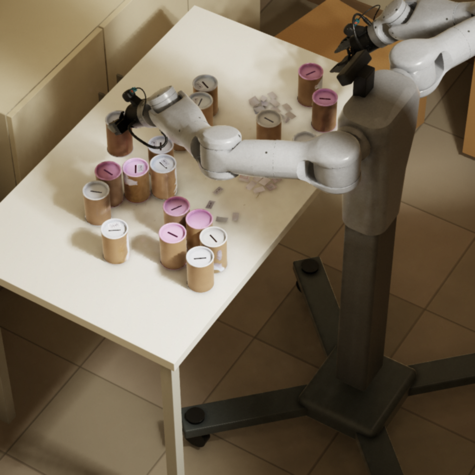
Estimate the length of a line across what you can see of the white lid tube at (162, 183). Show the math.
True size ≈ 6.9 cm
Endpoints: (151, 184), (176, 182)
Size in pixels = √((176 - 151)² + (184 - 182)²) = 25 px
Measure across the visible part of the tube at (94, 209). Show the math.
True size ≈ 7.0 cm
Endpoints: (84, 211), (110, 208)
Size in pixels = √((110 - 84)² + (211 - 208)²) = 26 px
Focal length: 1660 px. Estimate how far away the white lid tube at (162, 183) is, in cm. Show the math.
Distance = focal length × true size / size in pixels = 1660 × 6.9 / 25 = 458.2 cm
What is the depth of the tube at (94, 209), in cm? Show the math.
Distance = focal length × true size / size in pixels = 1660 × 7.0 / 26 = 446.9 cm
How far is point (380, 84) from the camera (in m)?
4.04
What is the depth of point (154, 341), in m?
4.20
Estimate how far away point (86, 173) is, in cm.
460.2
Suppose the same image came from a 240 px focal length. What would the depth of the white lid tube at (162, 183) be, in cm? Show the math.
Distance = focal length × true size / size in pixels = 240 × 6.9 / 25 = 66.2 cm
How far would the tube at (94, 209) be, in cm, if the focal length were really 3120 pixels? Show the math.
Distance = focal length × true size / size in pixels = 3120 × 7.0 / 26 = 840.0 cm
